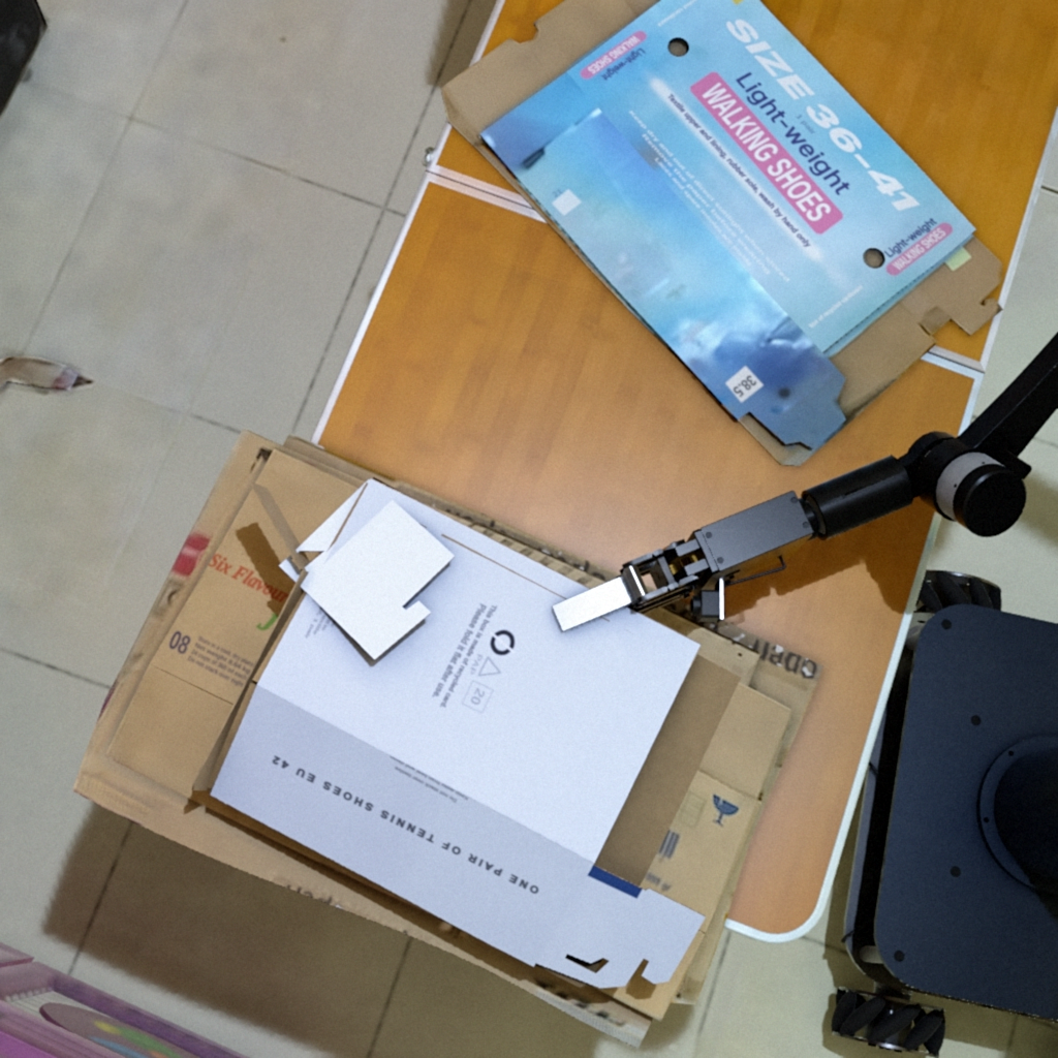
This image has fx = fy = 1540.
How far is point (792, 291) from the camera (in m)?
1.542
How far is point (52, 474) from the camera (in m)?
2.173
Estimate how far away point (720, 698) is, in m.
1.289
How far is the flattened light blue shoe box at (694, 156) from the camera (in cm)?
160.7
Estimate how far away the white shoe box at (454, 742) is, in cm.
128.3
